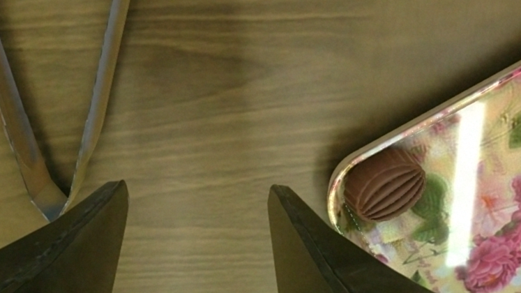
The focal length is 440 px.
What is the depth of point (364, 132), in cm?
21.0
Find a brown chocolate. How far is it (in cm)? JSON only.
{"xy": [398, 181], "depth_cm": 19.2}
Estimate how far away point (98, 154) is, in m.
0.214
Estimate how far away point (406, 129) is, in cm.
19.2
